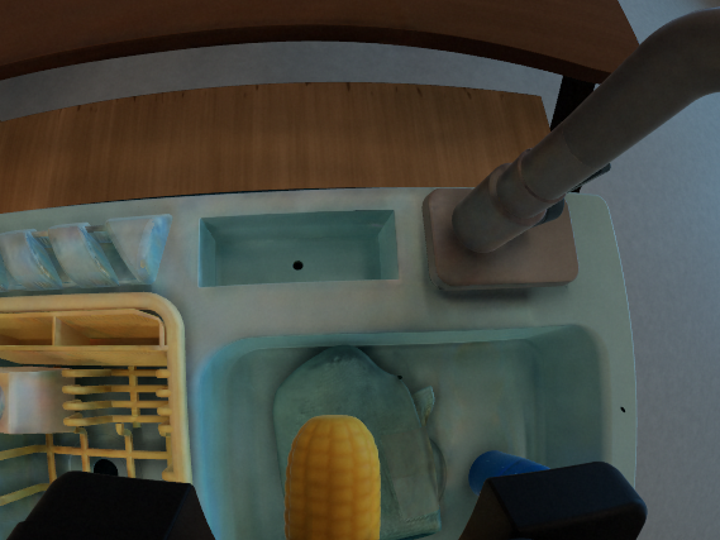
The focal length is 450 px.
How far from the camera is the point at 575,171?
126 mm

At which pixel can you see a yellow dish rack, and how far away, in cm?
(27, 331), 19.1 cm

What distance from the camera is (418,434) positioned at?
0.241 meters

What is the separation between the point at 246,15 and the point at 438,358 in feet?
0.743

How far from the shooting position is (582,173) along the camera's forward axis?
126 millimetres

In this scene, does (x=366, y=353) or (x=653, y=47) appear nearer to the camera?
(x=653, y=47)

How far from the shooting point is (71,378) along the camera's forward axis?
0.648 ft

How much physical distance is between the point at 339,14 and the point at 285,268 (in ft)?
0.483

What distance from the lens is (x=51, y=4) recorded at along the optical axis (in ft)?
0.671

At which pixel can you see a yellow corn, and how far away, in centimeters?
(335,512), 12.6 centimeters

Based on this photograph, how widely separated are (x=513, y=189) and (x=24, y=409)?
8.83 inches

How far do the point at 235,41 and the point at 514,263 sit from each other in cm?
19.1

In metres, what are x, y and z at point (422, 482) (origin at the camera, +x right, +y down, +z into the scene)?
(0.038, 0.121, 0.235)

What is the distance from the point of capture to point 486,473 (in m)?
0.224

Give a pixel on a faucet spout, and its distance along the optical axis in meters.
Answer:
[544,170], 0.136 meters

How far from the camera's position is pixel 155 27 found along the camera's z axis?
0.682 feet

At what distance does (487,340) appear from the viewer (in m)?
0.264

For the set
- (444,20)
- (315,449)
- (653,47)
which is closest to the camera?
(653,47)

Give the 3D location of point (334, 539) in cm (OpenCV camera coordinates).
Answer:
(-0.6, 8.5, 12.4)

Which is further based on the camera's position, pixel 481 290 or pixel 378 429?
pixel 378 429
